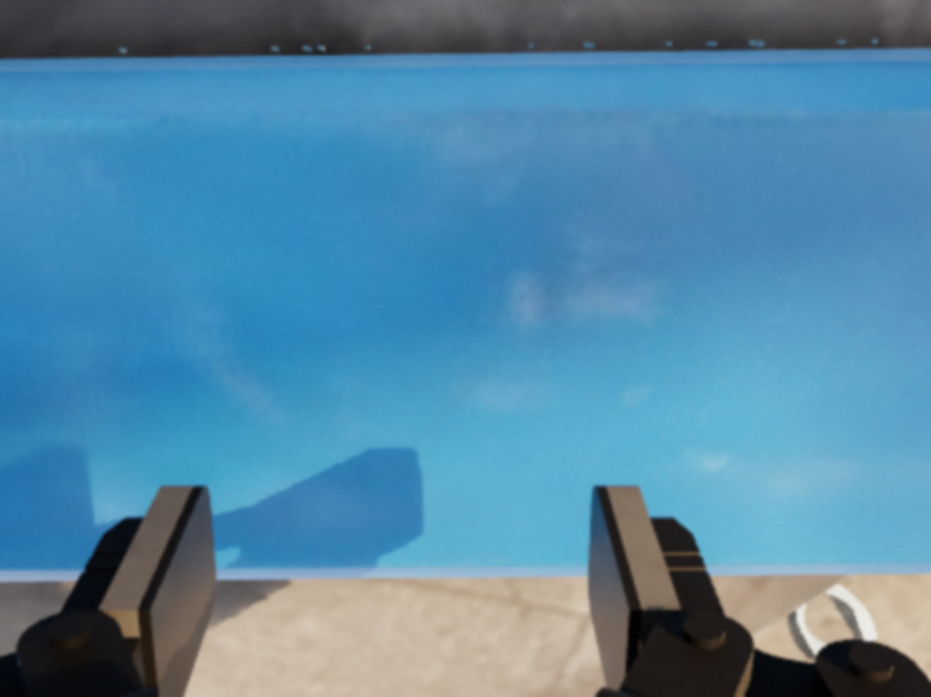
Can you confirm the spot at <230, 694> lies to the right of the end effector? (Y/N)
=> N
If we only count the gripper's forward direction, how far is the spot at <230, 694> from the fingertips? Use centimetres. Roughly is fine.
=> 8 centimetres
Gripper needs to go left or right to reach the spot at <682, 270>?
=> right
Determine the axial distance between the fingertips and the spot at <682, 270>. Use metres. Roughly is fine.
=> 0.05 metres
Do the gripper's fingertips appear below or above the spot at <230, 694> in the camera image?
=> above
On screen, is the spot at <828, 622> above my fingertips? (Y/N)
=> N
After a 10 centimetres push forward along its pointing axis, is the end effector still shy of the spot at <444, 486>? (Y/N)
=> N
